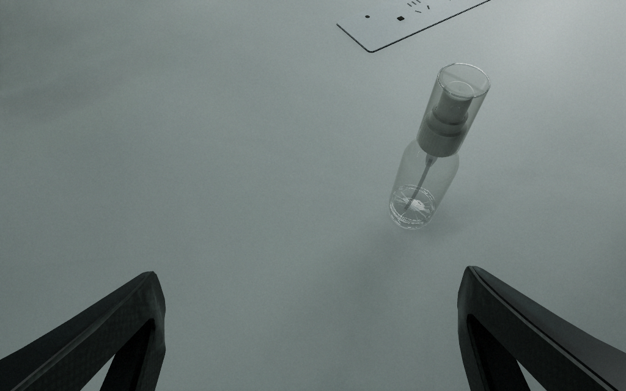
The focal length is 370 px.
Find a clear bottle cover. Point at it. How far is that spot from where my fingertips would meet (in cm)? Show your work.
Where the fingertips would meet: pixel (308, 289), depth: about 9.9 cm
Clear bottle cover: pixel (436, 132), depth: about 17.9 cm
Forward = object depth - fingertip depth = 17.9 - 9.9 = 8.0 cm
Right of the fingertips: about 6.1 cm
Down from the fingertips: about -5.6 cm
Distance = sqrt(forward^2 + right^2 + down^2) = sqrt(8.0^2 + 6.1^2 + (-5.6)^2) = 11.5 cm
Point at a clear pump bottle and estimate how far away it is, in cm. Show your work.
Location: (418, 198)
Edge pixels: (395, 178), (445, 194)
Apparent size = sqrt((445 - 395)^2 + (194 - 178)^2) = 52 px
Real size: about 3.1 cm
Depth = focal length * real size / apparent size = 370 * 3.1 / 52 = 22.1 cm
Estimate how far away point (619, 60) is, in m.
0.35
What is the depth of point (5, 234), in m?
0.26
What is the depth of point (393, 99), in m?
0.33
